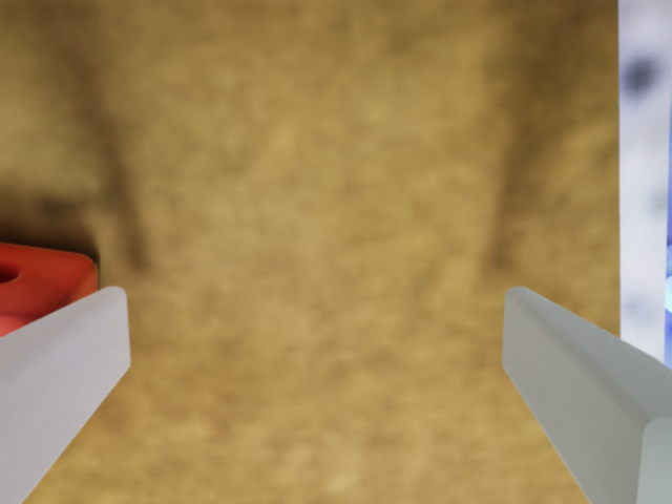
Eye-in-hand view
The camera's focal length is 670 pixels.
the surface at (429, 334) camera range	6.6 in
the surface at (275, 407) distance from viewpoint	7.0 in
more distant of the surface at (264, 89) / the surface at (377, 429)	the surface at (377, 429)
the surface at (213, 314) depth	6.5 in
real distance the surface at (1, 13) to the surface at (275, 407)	4.4 in
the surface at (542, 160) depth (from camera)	5.9 in
